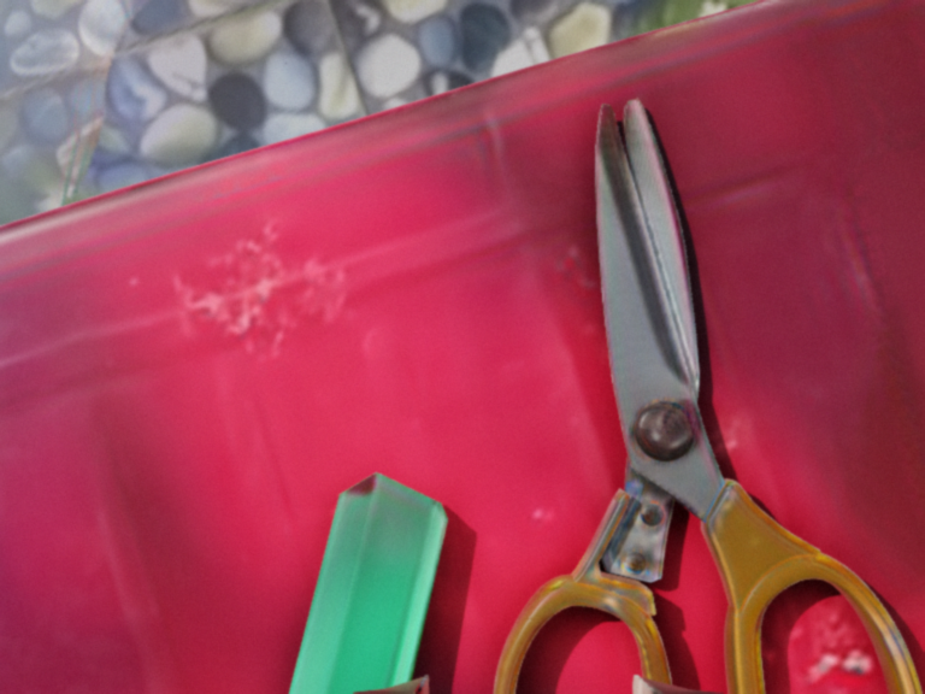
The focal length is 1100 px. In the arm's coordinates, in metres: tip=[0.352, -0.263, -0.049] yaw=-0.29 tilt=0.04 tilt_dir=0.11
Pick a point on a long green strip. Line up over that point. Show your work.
Long green strip: at (359, 589)
Where the gripper would land: (520, 645)
Offset right in the picture: about -0.039 m
Offset up in the picture: about 0.012 m
Picture right, in the arm's axes = (cos(yaw), sin(yaw)) = (cos(-0.29), sin(-0.29)) = (0.958, -0.286)
Picture up, in the arm's axes = (-sin(yaw), cos(yaw)) = (0.286, 0.958)
Move = offset right * picture right + offset up * picture up = -0.039 * (0.958, -0.286) + 0.012 * (0.286, 0.958) = (-0.034, 0.023) m
Goal = tip + move = (0.352, -0.263) + (-0.034, 0.023) = (0.318, -0.240) m
Distance to move = sqrt((-0.034)^2 + 0.023^2) = 0.041 m
Lined up to begin with (within 0.02 m)? 0.041 >= 0.02, so no
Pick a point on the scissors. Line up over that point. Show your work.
Scissors: at (663, 424)
Where the gripper would land: (520, 645)
Offset right in the picture: about 0.034 m
Offset up in the picture: about 0.053 m
Picture right, in the arm's axes = (cos(yaw), sin(yaw)) = (cos(-0.29), sin(-0.29)) = (0.958, -0.286)
Picture up, in the arm's axes = (-sin(yaw), cos(yaw)) = (0.286, 0.958)
Move = offset right * picture right + offset up * picture up = 0.034 * (0.958, -0.286) + 0.053 * (0.286, 0.958) = (0.048, 0.041) m
Goal = tip + move = (0.352, -0.263) + (0.048, 0.041) = (0.400, -0.222) m
Distance to move = sqrt(0.048^2 + 0.041^2) = 0.063 m
Lined up to begin with (within 0.02 m)? 0.063 >= 0.02, so no
